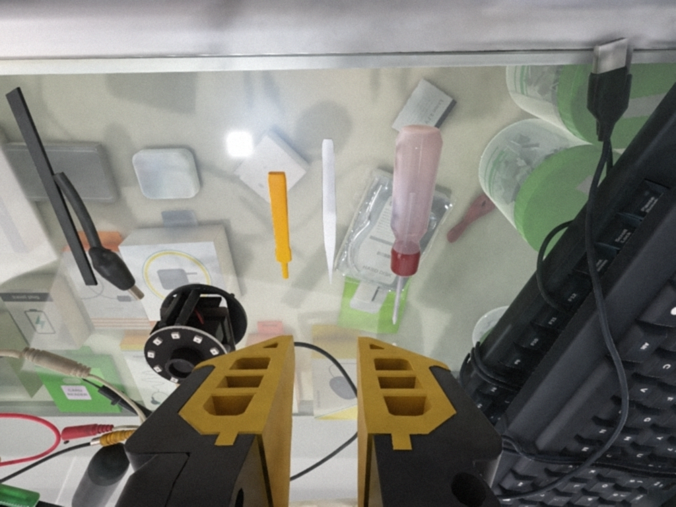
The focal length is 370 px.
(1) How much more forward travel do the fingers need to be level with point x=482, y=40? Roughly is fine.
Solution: That'd be 9 cm.
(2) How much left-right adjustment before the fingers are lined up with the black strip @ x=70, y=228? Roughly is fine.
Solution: Around 15 cm to the left.
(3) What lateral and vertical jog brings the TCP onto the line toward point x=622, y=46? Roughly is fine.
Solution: Needs 13 cm to the right and 10 cm up to point at point x=622, y=46.
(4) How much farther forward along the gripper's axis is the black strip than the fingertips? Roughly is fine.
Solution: 9 cm or so.
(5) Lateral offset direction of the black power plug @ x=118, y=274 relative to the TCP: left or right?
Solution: Going by the photo, left.
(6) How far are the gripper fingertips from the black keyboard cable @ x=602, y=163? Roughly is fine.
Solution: 16 cm.
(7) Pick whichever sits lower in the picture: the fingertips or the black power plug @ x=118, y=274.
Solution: In the picture, the fingertips appear lower than the black power plug @ x=118, y=274.
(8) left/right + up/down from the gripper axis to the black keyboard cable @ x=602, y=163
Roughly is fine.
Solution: The sideways and vertical offset from the gripper's axis to the black keyboard cable @ x=602, y=163 is 14 cm to the right and 5 cm up.
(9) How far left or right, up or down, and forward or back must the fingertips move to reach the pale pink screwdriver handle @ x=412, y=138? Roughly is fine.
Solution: That's 4 cm to the right, 6 cm up and 7 cm forward.
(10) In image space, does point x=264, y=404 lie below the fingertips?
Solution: Yes.
